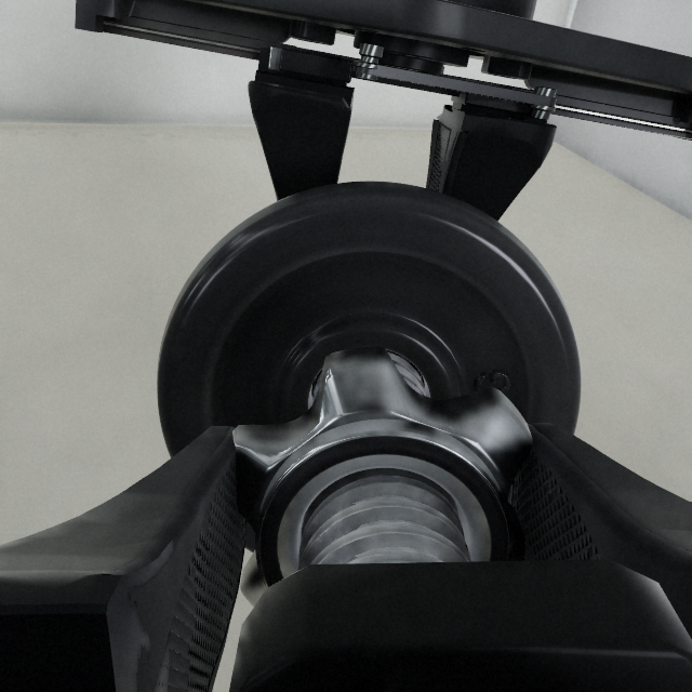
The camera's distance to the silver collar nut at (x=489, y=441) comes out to 12 cm.
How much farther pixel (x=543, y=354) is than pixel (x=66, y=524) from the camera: 8 cm.
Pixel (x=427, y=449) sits 11 cm from the camera.
